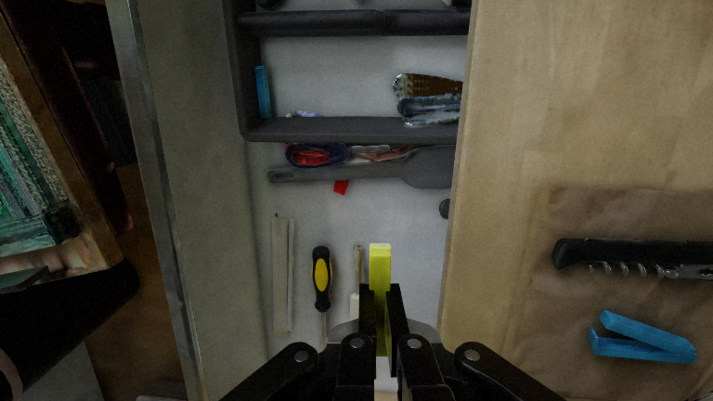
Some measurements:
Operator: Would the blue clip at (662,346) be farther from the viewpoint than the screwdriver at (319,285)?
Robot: No
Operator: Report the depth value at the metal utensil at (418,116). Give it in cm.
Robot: Estimated at 38.4 centimetres.
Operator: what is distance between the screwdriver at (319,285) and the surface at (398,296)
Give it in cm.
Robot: approx 32.9 centimetres
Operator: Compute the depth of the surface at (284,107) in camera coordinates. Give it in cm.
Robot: 41.7 centimetres, roughly.
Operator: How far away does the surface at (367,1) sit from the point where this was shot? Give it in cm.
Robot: Around 36.9 centimetres.
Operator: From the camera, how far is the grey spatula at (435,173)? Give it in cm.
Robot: Somewhere near 41.2 centimetres.
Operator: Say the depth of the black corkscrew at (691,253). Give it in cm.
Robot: Somewhere near 20.8 centimetres.
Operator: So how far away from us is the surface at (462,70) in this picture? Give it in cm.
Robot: Its depth is about 37.4 centimetres.
